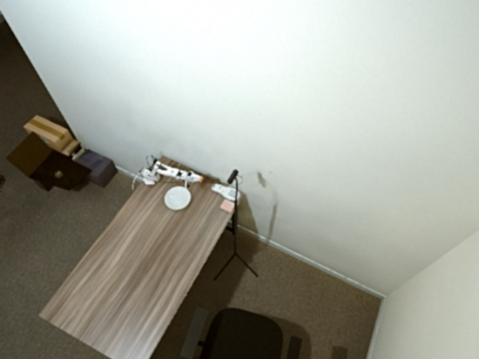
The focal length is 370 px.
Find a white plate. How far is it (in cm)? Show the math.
Location: (178, 197)
Endpoints: (166, 203), (188, 192)
Span in pixels = √((188 - 166)² + (203 - 192)²) = 25 px
Physical span ≈ 16.6 cm
Depth = focal length · physical span / span in pixels = 370 · 16.6 / 25 = 245.7 cm
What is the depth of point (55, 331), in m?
2.678
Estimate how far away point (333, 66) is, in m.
1.468
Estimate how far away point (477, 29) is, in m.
1.125
